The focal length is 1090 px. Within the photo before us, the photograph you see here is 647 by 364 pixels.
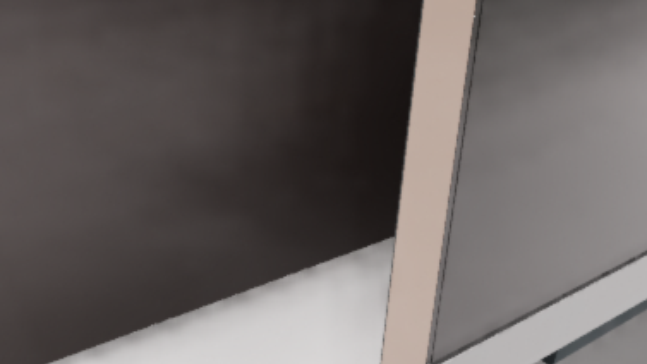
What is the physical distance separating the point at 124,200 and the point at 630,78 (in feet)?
0.68

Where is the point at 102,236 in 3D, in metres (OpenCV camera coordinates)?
(-0.084, 0.020, 0.408)

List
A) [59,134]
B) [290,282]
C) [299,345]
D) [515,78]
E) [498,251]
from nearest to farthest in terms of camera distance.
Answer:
[515,78], [498,251], [59,134], [299,345], [290,282]

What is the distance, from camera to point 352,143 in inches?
18.90

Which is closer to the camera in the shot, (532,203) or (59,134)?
(532,203)

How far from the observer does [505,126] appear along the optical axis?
240mm

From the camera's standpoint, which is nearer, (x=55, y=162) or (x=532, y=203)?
(x=532, y=203)

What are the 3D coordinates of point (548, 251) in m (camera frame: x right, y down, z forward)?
(0.056, 0.017, 0.274)

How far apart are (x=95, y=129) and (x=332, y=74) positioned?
11.1 cm

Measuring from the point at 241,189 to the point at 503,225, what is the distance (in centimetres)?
20.6

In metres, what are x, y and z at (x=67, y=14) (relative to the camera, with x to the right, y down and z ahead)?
(-0.084, -0.055, 0.355)

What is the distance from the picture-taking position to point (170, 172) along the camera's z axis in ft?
1.37

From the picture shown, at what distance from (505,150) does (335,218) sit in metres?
0.26

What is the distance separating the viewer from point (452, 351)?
0.855 feet

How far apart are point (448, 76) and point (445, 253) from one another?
0.135 feet

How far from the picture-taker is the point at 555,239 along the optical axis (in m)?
0.28

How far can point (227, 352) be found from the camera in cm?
46.7

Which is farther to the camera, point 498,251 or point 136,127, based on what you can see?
point 136,127

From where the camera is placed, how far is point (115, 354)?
457 mm

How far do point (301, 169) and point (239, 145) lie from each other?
0.132 ft

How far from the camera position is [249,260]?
470 mm

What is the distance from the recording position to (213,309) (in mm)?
492

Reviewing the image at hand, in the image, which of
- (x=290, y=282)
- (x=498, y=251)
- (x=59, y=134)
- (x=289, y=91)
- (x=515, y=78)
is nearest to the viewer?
(x=515, y=78)
